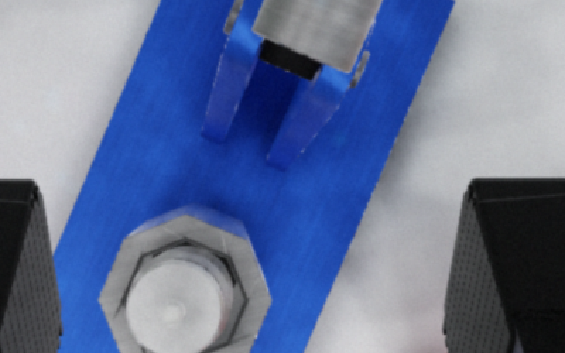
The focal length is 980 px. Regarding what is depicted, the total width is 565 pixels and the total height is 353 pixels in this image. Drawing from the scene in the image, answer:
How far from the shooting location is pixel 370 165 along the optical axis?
0.277 meters

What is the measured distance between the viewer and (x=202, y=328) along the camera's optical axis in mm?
193

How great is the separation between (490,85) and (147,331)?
14.3 centimetres

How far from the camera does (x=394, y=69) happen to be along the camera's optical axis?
0.909ft

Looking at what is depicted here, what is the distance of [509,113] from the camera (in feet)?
0.955

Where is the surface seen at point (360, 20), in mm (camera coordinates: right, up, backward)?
(11, 22, -140)

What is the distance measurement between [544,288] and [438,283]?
22.3 centimetres

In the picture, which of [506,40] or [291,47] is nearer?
[291,47]

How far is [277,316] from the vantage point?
0.276m

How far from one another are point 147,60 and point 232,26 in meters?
0.076

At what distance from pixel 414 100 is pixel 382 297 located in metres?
0.059

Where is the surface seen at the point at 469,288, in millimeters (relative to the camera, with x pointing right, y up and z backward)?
(15, -9, -81)

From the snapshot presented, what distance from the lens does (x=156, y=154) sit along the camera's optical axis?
10.77 inches

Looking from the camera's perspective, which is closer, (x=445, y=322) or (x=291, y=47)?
(x=445, y=322)

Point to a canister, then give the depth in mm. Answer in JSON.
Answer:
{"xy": [175, 304], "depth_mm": 187}

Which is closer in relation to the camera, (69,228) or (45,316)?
(45,316)

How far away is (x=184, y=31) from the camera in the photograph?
27.4 centimetres

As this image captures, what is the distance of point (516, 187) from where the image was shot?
0.081 metres
